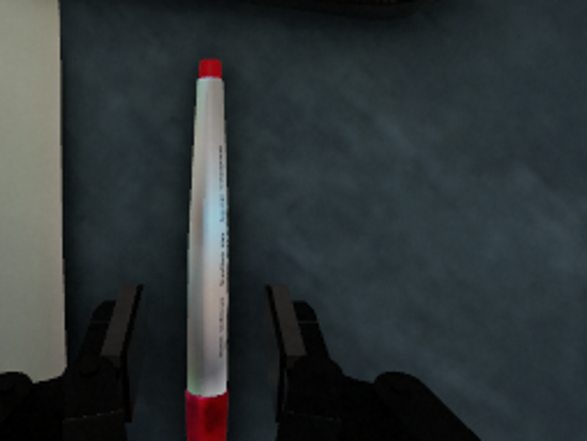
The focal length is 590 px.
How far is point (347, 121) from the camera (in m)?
0.207
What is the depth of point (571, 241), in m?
0.210
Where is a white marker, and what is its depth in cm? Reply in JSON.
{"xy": [209, 252], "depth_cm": 19.7}
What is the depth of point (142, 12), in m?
0.205
